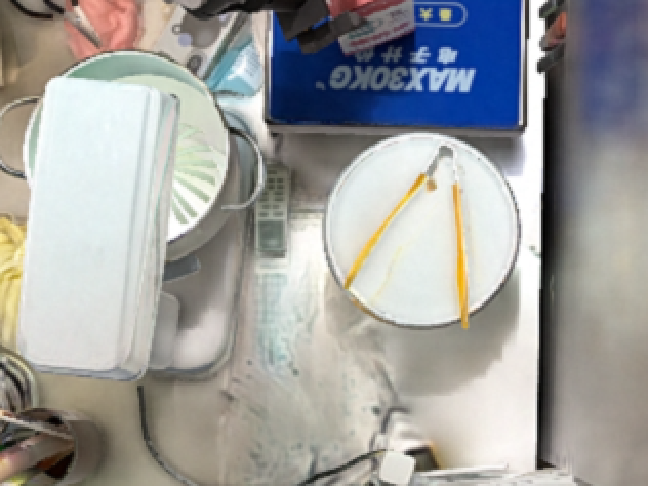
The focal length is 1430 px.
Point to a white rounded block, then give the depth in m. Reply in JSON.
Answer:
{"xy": [95, 240], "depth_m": 1.516}

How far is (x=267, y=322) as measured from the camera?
6.192ft

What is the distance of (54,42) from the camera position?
6.415ft

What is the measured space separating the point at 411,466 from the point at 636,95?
2.738 ft

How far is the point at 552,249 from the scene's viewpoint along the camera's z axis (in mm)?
1875

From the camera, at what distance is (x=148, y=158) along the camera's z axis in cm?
152.5

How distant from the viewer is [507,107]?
178.6 centimetres

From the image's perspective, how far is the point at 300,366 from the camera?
187.7cm

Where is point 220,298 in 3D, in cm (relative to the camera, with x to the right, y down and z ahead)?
(-13.2, 7.1, 185.4)

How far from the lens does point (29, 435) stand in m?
1.866

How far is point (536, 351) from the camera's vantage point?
185.5 cm

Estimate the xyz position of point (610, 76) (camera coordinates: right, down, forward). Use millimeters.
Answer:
(253, -147, 1259)

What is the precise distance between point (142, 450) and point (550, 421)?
531 mm

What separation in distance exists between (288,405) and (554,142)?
1.629 ft
